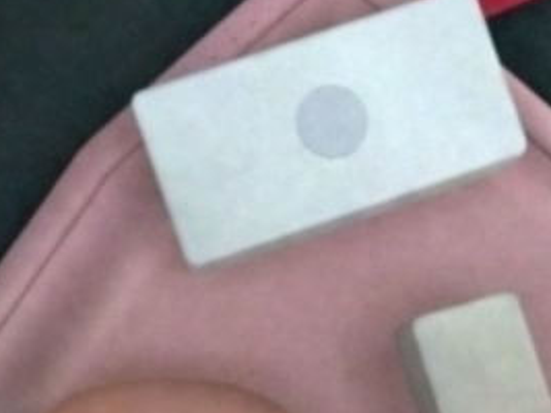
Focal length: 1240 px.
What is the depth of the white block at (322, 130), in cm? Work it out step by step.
Physical size ≈ 7.8 cm
Opposite edges: (159, 187), (501, 69)
Size in pixels = √((501 - 159)² + (187 - 69)²) = 362 px
Distance = focal length × physical size / size in pixels = 1240 × 7.8 / 362 = 26.7 cm
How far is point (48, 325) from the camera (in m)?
0.280
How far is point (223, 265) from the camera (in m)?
0.275
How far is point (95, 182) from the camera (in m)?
0.280
